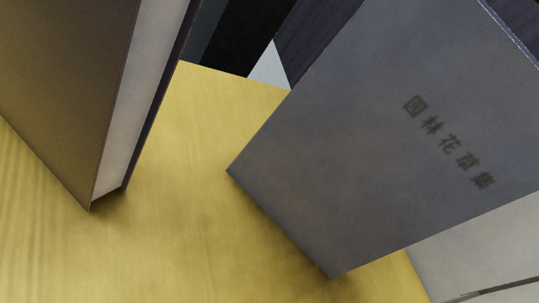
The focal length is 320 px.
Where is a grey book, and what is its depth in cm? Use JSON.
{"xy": [355, 128], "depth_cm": 24.7}
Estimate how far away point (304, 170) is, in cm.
29.2
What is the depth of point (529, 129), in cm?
19.3
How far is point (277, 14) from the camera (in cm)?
58.3
